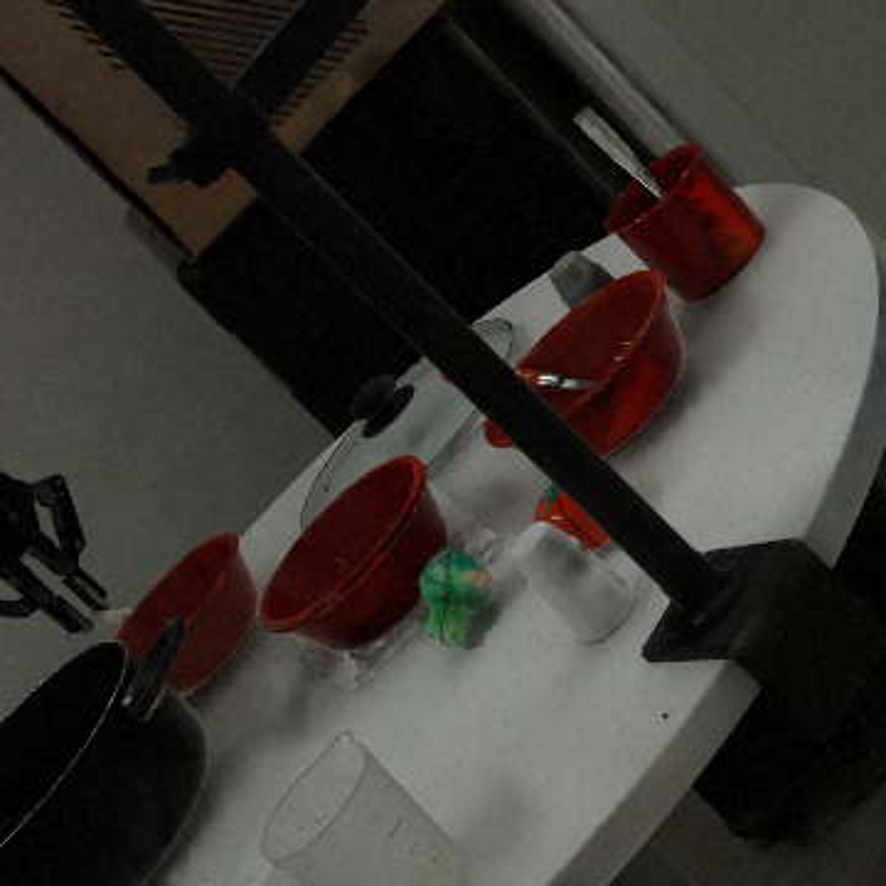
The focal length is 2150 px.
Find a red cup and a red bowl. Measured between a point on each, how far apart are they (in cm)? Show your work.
Red cup: pixel (697, 239), depth ≈ 148.7 cm
Red bowl: pixel (395, 493), depth ≈ 157.4 cm
Difference across the image ≈ 27.3 cm
Depth difference = 157.4 - 148.7 = 8.7 cm
Distance = sqrt(difference across the image^2 + depth difference^2) = sqrt(27.3^2 + 8.7^2) = 28.7 cm
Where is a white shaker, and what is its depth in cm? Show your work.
Position in the image: (584, 594)
Edge pixels: (524, 530), (620, 626)
Size in the image = sqrt((620 - 524)^2 + (626 - 530)^2) = 136 px
Physical size ≈ 7.8 cm
Depth = focal length * physical size / size in the image = 2150 * 7.8 / 136 = 123.3 cm
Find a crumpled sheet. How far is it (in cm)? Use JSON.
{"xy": [353, 675], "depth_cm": 148.6}
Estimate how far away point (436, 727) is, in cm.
133.8
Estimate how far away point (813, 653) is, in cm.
113.4
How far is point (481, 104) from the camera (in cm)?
204.0
